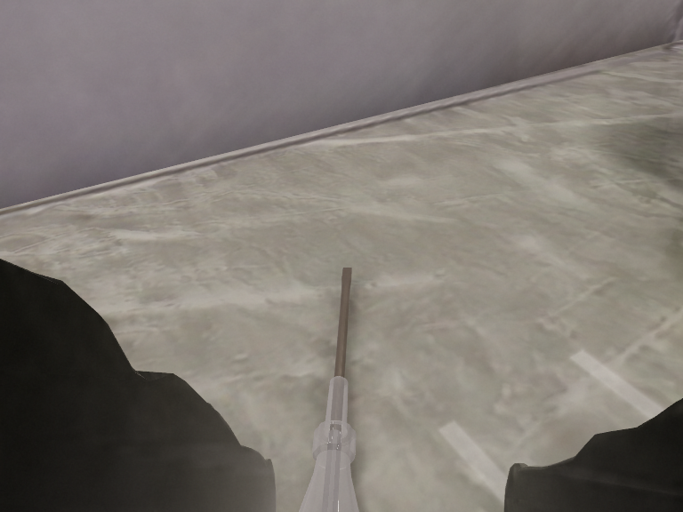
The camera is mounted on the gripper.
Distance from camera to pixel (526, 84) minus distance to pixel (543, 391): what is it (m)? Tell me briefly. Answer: 0.216 m farther.
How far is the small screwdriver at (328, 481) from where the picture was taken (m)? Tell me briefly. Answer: Around 0.109 m.
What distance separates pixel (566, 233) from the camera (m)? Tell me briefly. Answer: Roughly 0.204 m from the viewpoint.
